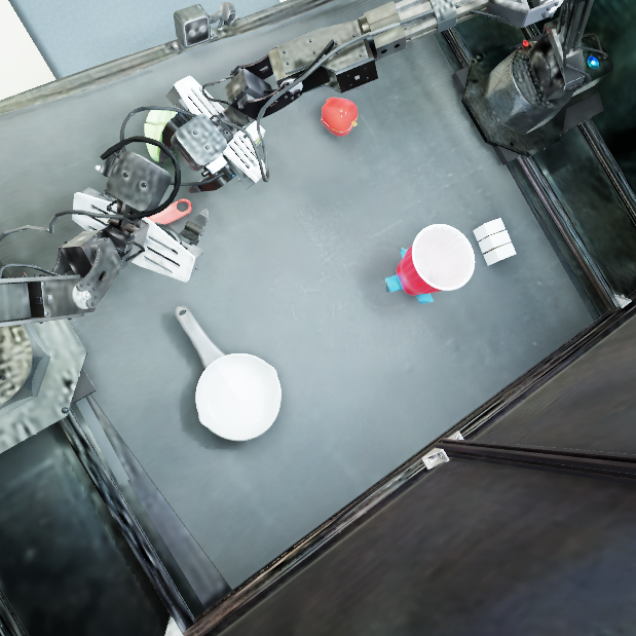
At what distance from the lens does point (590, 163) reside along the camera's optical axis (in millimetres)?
1022

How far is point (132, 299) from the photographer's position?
767 millimetres

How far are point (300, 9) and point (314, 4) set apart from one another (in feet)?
0.097

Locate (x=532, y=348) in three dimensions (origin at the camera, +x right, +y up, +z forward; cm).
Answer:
(37.2, -5.4, 91.9)

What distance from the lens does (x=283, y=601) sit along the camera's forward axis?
671mm

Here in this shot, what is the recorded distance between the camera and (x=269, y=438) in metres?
0.781

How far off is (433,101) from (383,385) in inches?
20.27

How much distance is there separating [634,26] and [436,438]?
2.558ft

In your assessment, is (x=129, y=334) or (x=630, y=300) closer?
(x=129, y=334)

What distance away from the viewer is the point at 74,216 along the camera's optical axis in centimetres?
62.5

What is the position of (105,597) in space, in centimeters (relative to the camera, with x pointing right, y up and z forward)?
(-27.4, -36.0, 69.6)

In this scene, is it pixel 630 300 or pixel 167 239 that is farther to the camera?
pixel 630 300

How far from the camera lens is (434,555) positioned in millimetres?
566

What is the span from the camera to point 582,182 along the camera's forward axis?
101.0 cm

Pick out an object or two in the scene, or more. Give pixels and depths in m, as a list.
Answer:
- red toy apple (338, 110): 0.840 m
- red plastic cup (446, 252): 0.839 m
- white frying pan (246, 405): 0.778 m

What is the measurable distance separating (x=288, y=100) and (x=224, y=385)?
0.393 meters

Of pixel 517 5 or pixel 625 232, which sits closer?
pixel 517 5

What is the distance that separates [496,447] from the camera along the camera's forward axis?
0.685m
